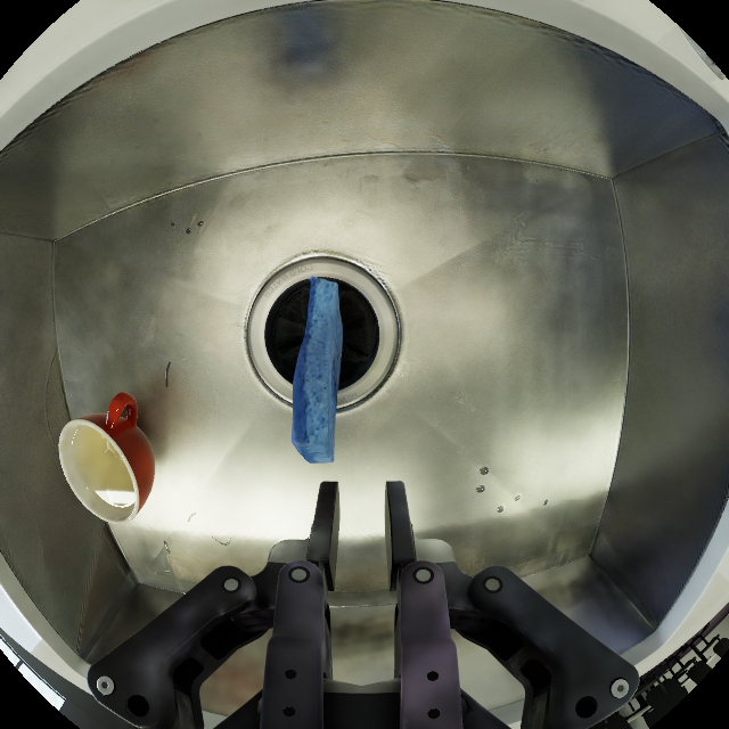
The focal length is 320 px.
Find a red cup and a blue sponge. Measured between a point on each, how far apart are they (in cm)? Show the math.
Red cup: pixel (92, 444), depth ~ 18.6 cm
Blue sponge: pixel (310, 374), depth ~ 16.7 cm
Difference in the image plane ~ 20.1 cm
Depth difference = 18.6 - 16.7 = 1.9 cm
Total distance = sqrt(difference in the image plane**2 + depth difference**2) = sqrt(20.1**2 + 1.9**2) = 20.2 cm
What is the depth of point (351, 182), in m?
0.209
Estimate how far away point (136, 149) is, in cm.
12.9
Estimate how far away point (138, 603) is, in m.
0.233
